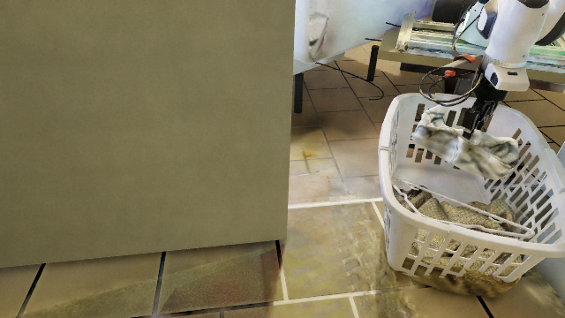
What's the camera's distance to the crumpled cloth at pixel (495, 151)?
It's about 93.8 centimetres away.
From this vantage point, how far off is point (516, 11)?
I'd say 73.3 centimetres.
How far is the white laundry basket at pixel (504, 124) beyond the white coat hanger at pixel (511, 234) as seen from the camera?
28.8 centimetres.
Which is nearest the camera out of point (411, 100) and point (224, 80)?
Point (224, 80) is closer to the camera.
Quick one: point (142, 72) nearer the lens than point (148, 197)?
yes
What's the distance between the crumpled cloth at pixel (495, 151) and point (401, 195)?
Approximately 28.0 centimetres.
Identify whichever of point (401, 195) and point (219, 204) lies farther from the camera.
Probably point (401, 195).
Give the 3D distance separating point (148, 197) and the white laundry basket at pixel (504, 124).
It's about 104.1 centimetres.
